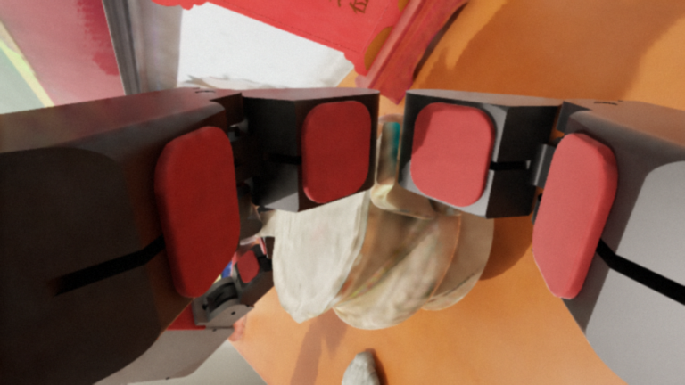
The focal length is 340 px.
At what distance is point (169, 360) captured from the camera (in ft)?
1.336

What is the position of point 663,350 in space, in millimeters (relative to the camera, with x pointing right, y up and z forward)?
(52, -26, 55)

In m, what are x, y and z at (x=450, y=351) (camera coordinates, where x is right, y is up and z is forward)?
(0.093, -0.137, 0.290)

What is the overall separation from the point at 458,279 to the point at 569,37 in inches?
7.45

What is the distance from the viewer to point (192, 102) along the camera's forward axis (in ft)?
0.270

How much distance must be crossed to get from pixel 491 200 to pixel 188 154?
9.3 centimetres

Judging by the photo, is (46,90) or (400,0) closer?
(400,0)

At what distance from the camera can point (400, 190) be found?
18.0cm

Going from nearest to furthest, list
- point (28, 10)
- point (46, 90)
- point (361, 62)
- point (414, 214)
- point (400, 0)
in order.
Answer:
1. point (414, 214)
2. point (400, 0)
3. point (361, 62)
4. point (28, 10)
5. point (46, 90)

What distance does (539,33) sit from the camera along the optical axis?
264mm

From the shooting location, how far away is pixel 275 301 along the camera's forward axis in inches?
30.04

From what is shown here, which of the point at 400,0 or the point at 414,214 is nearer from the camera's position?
the point at 414,214

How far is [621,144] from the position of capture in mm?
61

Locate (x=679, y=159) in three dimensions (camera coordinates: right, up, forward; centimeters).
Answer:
(5.0, 0.5, 5.0)

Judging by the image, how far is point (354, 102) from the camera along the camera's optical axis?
115mm

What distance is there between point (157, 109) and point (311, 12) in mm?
314

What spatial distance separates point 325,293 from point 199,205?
0.438 feet

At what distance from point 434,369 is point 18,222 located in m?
0.327

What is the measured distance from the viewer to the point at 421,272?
0.193 meters

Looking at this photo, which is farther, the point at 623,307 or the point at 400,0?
the point at 400,0

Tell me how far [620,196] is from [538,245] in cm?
3.1

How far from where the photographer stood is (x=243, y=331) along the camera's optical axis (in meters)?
0.992

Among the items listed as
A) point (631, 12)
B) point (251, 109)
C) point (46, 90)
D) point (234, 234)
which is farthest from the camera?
point (46, 90)
